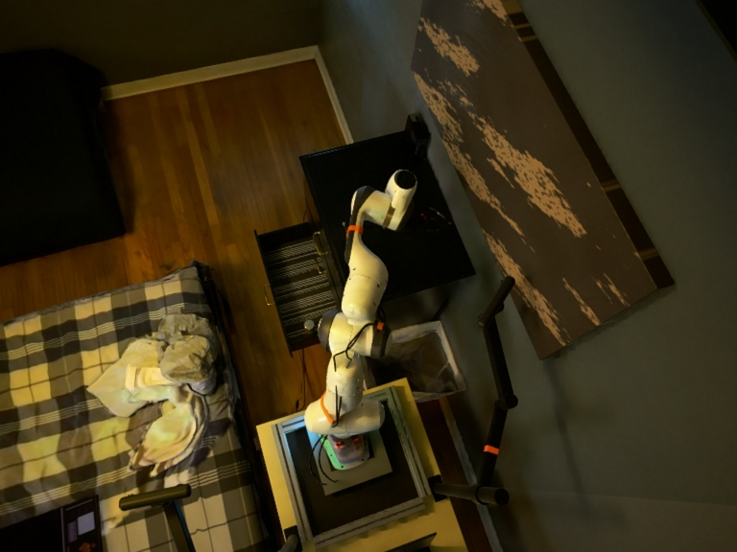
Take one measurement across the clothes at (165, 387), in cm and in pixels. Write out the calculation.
True span ≈ 51.9 cm
Opposite edges: (131, 344), (204, 434)
Apparent span = √((204 - 131)² + (434 - 344)²) = 116 px
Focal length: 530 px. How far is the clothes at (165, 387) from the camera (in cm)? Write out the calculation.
Depth = focal length · true span / apparent span = 530 · 51.9 / 116 = 237.1 cm
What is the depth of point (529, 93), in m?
1.253
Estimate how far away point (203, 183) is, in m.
3.366
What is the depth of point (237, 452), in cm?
226.3
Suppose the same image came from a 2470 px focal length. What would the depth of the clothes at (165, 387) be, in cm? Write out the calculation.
Depth = focal length · true span / apparent span = 2470 · 51.9 / 116 = 1105.1 cm
